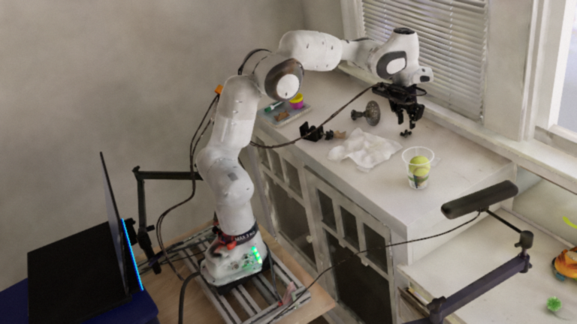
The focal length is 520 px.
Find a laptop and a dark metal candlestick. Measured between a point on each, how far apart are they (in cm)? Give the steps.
Laptop: at (60, 289), depth ≈ 144.1 cm
Dark metal candlestick: at (368, 115), depth ≈ 195.1 cm
Offset across the image ≈ 106.5 cm
Depth offset = 195.1 - 144.1 = 51.0 cm
Distance = √(offset across the image² + depth offset²) = √(106.5² + 51.0²) = 118.1 cm
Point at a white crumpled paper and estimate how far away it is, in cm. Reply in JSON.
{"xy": [376, 148], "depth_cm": 181.9}
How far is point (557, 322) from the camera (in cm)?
140.4
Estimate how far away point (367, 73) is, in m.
2.122
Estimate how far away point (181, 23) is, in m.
2.099
